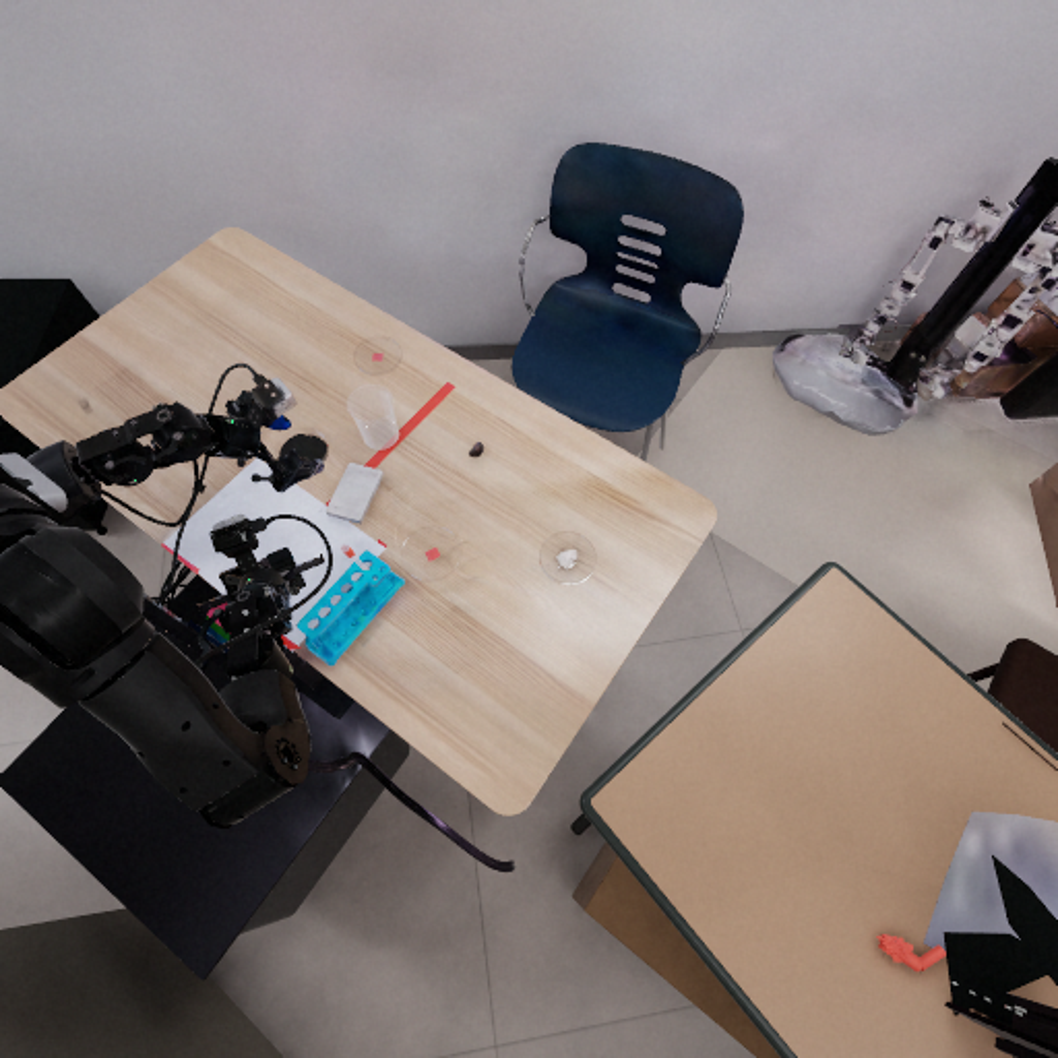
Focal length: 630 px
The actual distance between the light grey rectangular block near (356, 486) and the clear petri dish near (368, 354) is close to 0.301 meters.
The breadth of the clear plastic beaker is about 0.063 meters.
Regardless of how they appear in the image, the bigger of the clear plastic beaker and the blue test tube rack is the blue test tube rack.
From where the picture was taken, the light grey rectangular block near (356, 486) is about 1.058 meters away.
